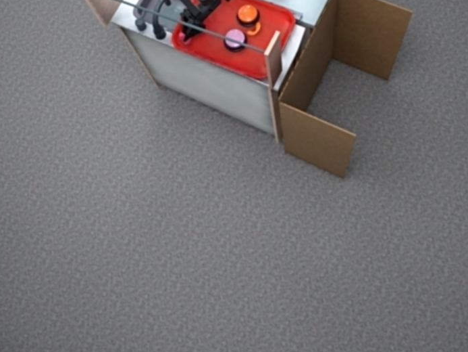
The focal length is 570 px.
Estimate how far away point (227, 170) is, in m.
2.722
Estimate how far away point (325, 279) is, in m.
2.499
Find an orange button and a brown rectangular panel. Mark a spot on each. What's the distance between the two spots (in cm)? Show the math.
Orange button: pixel (245, 18), depth ≈ 211.3 cm
Brown rectangular panel: pixel (364, 43), depth ≈ 256.2 cm
Offset across the image ≈ 54.5 cm
Depth offset = 256.2 - 211.3 = 44.9 cm
Distance = √(offset across the image² + depth offset²) = √(54.5² + 44.9²) = 70.6 cm
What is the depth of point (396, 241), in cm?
252.0
